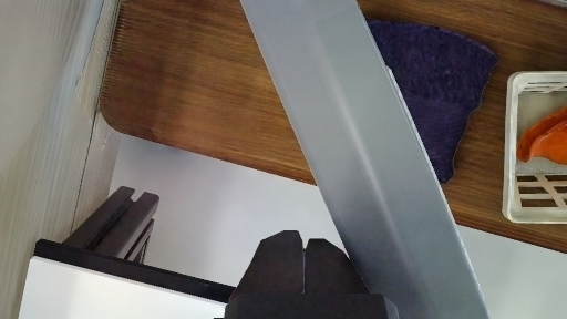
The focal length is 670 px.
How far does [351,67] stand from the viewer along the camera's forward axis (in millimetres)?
154

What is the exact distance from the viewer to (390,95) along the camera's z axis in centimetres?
15.2

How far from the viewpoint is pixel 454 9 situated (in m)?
0.48

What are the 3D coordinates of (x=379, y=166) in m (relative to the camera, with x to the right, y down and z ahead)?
(0.022, 0.002, 0.153)

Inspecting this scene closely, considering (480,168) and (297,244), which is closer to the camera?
(297,244)

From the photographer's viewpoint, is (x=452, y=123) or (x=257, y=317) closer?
(x=257, y=317)

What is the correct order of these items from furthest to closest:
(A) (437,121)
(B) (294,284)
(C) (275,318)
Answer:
1. (A) (437,121)
2. (B) (294,284)
3. (C) (275,318)

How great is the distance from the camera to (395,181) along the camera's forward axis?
0.503ft

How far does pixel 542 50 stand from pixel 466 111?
0.232 feet

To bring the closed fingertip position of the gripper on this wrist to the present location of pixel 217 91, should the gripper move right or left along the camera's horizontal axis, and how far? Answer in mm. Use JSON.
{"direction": "left", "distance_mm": 52}

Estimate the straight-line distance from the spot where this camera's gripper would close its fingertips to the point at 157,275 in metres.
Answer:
0.26

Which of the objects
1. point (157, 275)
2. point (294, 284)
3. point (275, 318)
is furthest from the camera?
point (157, 275)

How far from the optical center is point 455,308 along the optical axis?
0.16 meters

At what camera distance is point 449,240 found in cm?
15.6

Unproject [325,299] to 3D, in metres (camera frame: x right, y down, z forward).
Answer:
(0.007, 0.023, 0.109)

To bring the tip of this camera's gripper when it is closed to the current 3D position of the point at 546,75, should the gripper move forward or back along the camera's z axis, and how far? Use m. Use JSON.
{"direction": "forward", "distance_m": 0.247}

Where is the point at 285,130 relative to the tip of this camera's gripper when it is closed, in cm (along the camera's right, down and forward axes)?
(-0.3, -4.7, 31.1)

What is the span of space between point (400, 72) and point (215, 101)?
0.439 ft

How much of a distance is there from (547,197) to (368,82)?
1.155 ft

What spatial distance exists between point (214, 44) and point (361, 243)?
0.34 meters

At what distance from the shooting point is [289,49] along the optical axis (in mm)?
161

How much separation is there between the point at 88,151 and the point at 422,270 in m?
0.40

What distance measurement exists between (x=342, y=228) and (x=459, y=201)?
1.179ft

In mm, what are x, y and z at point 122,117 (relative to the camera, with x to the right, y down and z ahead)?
(-118, -30, 492)

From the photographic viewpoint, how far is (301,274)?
0.15 metres

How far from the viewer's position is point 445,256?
157 millimetres

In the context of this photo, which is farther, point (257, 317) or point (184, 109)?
point (184, 109)
